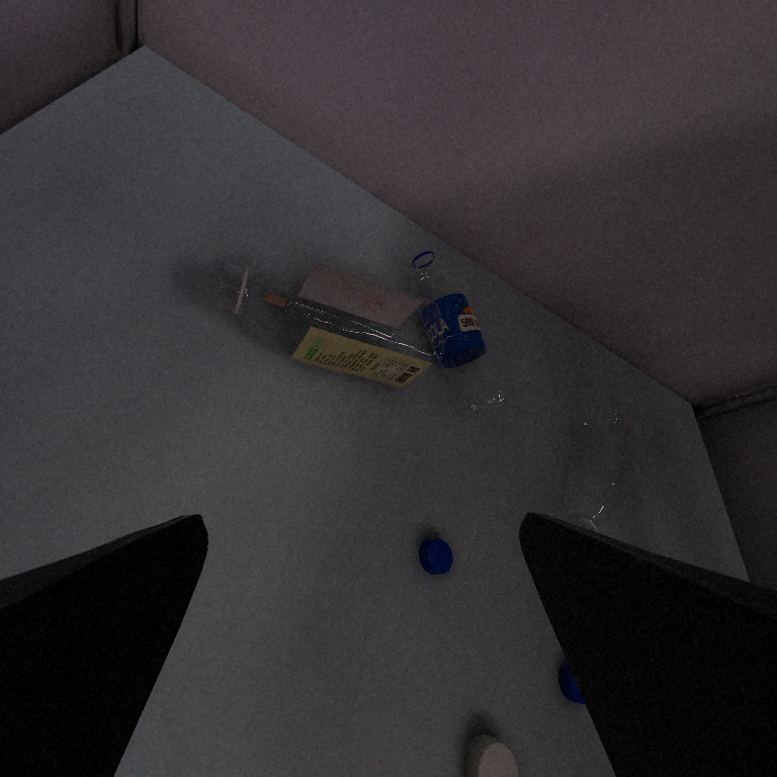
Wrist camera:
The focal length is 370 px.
Distance between end-effector fingertips and the clear bottle near (459,353), in cm?
Answer: 35.0 centimetres
How far off is pixel (193,488) from the hand's fingertips, in cm?
Answer: 22.2 centimetres
Which sits nearest the claw tips: the large clear bottle near (336,324) or pixel (570,741)?
Answer: the large clear bottle near (336,324)
